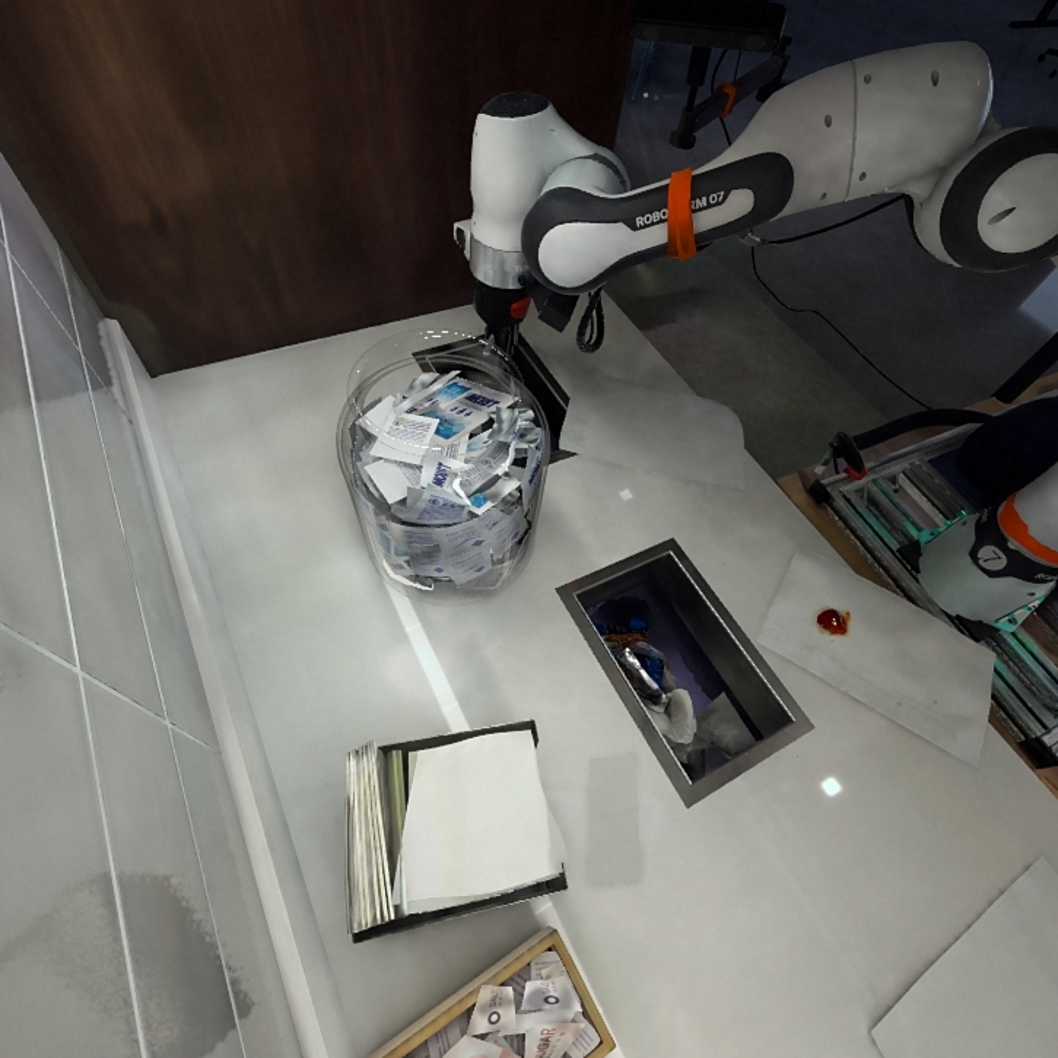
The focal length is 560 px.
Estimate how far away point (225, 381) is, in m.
0.826
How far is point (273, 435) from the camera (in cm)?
78.5
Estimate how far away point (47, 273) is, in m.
0.550
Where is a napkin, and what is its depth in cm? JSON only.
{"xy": [464, 839], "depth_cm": 45.7}
